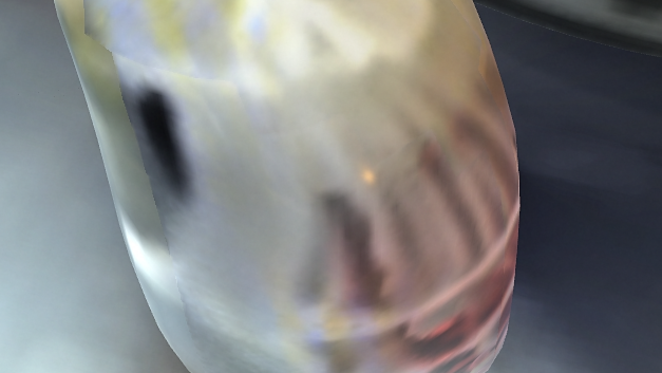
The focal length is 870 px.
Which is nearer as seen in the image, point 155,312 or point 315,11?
point 315,11

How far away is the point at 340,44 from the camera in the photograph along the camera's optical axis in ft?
0.360

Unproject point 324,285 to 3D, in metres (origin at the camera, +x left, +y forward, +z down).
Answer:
(0.001, 0.117, 0.013)

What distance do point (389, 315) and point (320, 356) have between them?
0.013m

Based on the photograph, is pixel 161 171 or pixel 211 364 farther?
pixel 211 364

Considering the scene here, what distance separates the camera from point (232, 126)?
10.9 centimetres

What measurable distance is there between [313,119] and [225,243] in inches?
0.85

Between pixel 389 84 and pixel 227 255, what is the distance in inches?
1.25

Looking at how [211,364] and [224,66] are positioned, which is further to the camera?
[211,364]

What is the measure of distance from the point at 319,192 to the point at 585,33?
0.107m

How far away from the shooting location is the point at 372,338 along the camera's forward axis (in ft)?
0.413

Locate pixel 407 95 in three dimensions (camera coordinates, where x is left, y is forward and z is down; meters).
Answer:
(-0.010, 0.112, -0.012)

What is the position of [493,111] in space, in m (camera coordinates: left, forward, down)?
(-0.023, 0.121, -0.010)

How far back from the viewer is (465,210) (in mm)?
120

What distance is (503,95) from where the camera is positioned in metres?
0.125

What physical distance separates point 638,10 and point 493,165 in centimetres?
7.6

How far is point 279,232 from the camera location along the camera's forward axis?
11.3cm

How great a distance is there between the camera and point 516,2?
0.627 feet

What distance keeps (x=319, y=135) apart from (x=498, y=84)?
0.101 feet

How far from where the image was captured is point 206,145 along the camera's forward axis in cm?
11.1

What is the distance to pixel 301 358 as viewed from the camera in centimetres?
13.1
